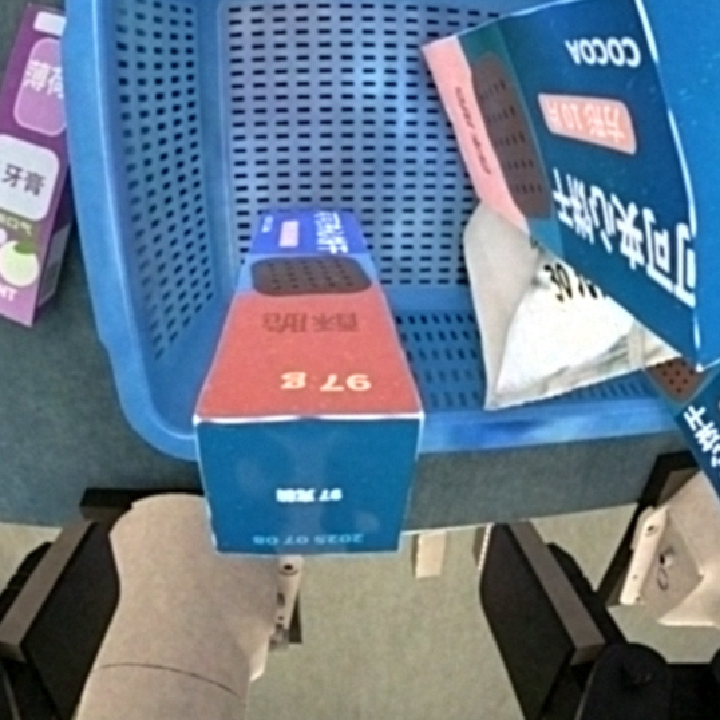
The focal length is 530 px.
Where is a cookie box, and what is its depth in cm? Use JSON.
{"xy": [281, 368], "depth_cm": 13.8}
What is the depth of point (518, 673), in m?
0.075
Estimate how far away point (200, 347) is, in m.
0.284
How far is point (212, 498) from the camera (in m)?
0.128
